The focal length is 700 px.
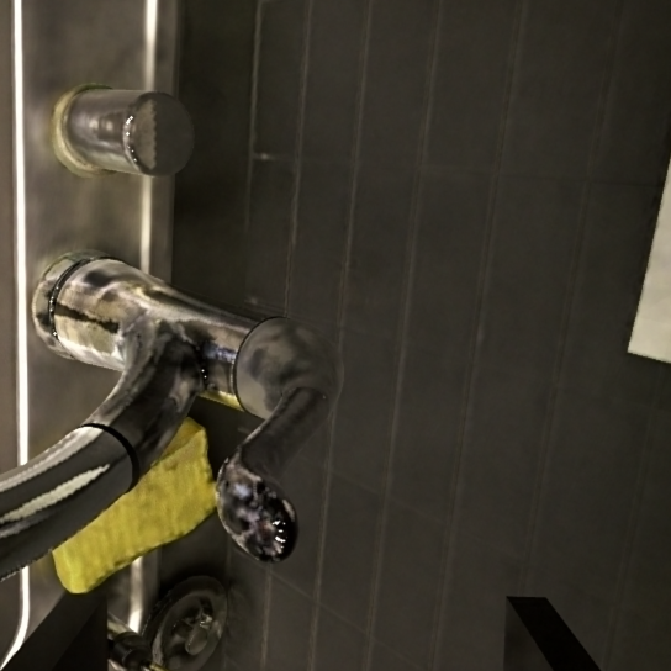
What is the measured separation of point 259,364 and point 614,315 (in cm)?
16.4

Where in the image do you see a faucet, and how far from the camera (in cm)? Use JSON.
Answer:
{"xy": [183, 327], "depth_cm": 31.2}

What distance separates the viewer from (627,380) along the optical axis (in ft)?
1.052

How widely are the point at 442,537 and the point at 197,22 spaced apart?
1.107ft

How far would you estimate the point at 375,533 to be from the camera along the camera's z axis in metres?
0.436

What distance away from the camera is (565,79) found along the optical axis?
325 millimetres

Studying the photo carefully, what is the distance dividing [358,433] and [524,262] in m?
0.153

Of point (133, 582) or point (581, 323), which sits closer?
point (581, 323)

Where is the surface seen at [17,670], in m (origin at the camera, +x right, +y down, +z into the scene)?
(-0.043, 0.045, 0.093)

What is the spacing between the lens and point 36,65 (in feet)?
1.170

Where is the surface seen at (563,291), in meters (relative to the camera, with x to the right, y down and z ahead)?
(0.108, -0.021, 0.337)

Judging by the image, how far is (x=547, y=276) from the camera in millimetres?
341

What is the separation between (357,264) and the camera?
0.422 m

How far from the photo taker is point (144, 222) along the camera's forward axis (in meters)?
0.421

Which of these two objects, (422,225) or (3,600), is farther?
(3,600)

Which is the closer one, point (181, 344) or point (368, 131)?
point (181, 344)

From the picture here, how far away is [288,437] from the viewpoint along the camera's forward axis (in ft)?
0.746

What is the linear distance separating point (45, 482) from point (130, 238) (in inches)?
9.56
